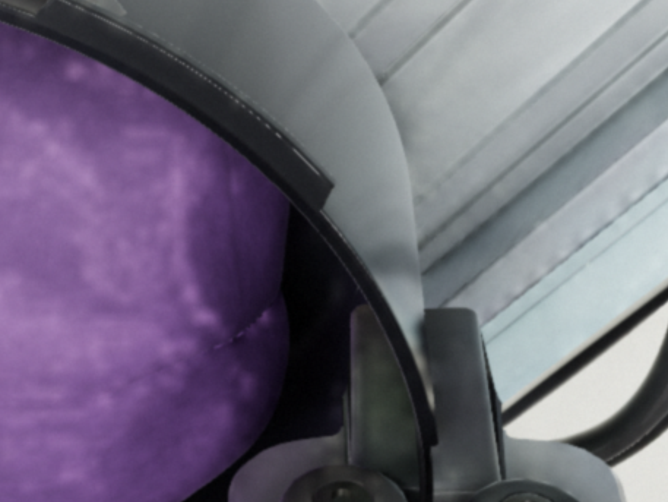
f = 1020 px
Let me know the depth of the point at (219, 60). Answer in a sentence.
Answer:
The depth is 3.9 inches.
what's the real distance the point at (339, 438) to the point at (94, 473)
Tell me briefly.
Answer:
1.8 inches or so.
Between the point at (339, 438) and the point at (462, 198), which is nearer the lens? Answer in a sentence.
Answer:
The point at (339, 438) is nearer.
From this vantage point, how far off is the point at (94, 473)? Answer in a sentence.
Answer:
I'd estimate 5.5 inches.
